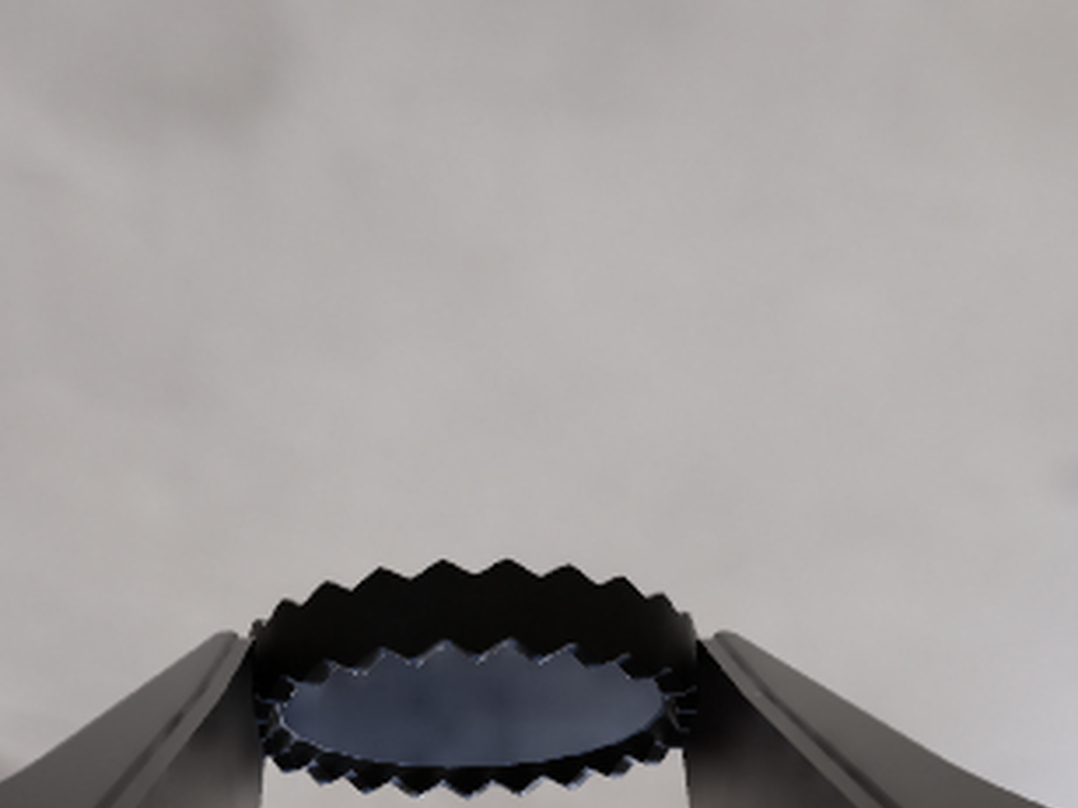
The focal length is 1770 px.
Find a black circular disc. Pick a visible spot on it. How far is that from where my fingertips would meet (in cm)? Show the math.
Where the fingertips would meet: at (460, 679), depth ≈ 12.0 cm
Black circular disc: at (463, 683), depth ≈ 11.5 cm
Ahead = object depth - fingertip depth = 11.5 - 12.0 = -0.5 cm
Right of the fingertips ≈ 0.0 cm
Down from the fingertips ≈ -0.1 cm
Distance = √(ahead² + right² + down²) = √((-0.5)² + 0.0² + (-0.1)²) = 0.5 cm
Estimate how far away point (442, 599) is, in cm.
10.8
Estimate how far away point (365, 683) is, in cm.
11.5
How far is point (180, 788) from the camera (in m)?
0.09
